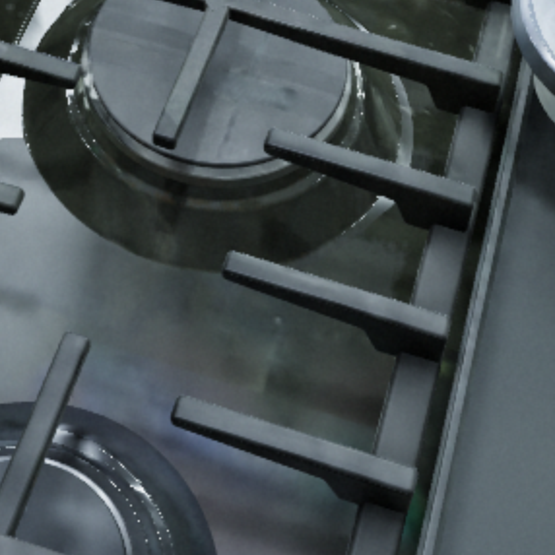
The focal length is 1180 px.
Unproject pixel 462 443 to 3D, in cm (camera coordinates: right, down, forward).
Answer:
(6.2, 5.5, 40.8)

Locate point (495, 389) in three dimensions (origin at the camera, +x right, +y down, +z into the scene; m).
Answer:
(0.076, 0.038, 0.418)

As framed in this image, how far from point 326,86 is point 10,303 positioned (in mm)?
159

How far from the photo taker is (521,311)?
43.3 centimetres

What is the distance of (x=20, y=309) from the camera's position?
18.84 inches

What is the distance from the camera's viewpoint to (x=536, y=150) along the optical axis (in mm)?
466

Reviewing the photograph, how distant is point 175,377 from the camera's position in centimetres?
47.3

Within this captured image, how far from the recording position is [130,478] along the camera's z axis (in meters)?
0.436

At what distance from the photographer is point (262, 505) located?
0.454 m

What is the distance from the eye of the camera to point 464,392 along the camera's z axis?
40.7cm

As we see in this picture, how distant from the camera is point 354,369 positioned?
0.483m

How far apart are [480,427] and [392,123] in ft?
0.568

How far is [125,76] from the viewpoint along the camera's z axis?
0.489 m

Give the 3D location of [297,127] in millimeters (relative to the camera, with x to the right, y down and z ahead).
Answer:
(8, -62, 487)
